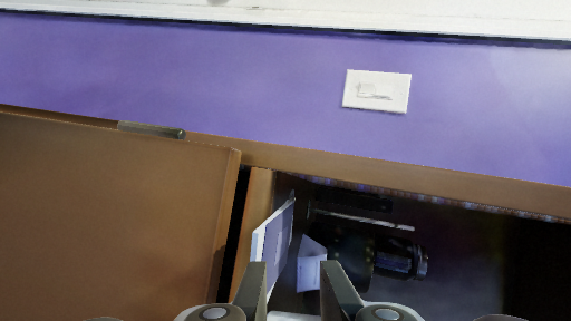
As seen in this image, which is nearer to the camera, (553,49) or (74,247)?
(74,247)

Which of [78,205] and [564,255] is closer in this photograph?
[78,205]

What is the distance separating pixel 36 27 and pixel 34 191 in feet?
2.799

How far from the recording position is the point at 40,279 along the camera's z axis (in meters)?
0.175

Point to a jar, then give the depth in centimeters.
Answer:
(410,265), 41.3 centimeters

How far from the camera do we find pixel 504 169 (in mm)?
512

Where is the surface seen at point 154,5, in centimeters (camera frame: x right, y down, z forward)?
(-32.1, -38.1, 69.0)

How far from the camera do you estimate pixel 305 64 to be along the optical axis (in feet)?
1.976

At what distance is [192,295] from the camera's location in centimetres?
15.4

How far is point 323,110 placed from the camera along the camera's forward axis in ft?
1.921

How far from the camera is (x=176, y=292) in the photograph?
15.6cm

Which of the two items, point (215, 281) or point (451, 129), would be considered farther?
point (451, 129)

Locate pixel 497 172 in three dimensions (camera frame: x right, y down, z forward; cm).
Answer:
(38.7, 2.1, 51.4)

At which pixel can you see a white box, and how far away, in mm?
(307, 281), 377 mm

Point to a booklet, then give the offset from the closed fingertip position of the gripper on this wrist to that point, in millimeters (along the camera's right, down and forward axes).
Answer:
(269, 237), offset (-12, -4, 53)

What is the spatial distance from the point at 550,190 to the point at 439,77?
0.475 m

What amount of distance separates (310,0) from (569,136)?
1.817 feet

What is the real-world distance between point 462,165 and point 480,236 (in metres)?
0.130

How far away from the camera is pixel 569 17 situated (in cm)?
51.5

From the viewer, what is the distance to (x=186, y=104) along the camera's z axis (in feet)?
2.128
